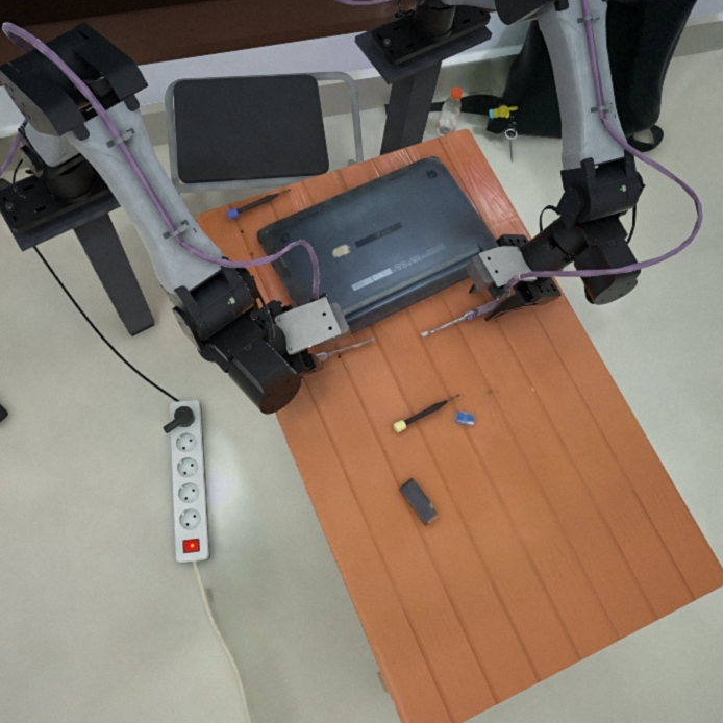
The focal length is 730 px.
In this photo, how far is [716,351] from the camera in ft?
5.181

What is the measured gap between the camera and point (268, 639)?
1.294m

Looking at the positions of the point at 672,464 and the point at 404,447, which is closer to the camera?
the point at 404,447

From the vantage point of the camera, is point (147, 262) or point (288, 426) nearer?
point (288, 426)

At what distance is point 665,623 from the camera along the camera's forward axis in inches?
53.63

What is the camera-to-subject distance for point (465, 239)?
108.0cm

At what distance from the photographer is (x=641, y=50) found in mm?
1518

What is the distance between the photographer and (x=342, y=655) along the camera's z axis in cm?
129.4

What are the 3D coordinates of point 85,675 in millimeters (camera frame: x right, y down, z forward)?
(-470, 536, 1248)

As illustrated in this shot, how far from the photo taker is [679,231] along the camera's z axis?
1.684 m

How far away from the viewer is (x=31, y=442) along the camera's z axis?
4.540 feet

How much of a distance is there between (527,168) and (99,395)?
1.076 meters

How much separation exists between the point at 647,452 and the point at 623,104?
965 mm

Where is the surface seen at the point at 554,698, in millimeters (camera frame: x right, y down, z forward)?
(342, 597, 1299)

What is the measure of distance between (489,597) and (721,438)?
2.740 feet

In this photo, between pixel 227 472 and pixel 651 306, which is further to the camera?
pixel 651 306

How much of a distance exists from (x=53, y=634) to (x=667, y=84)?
184.1 cm
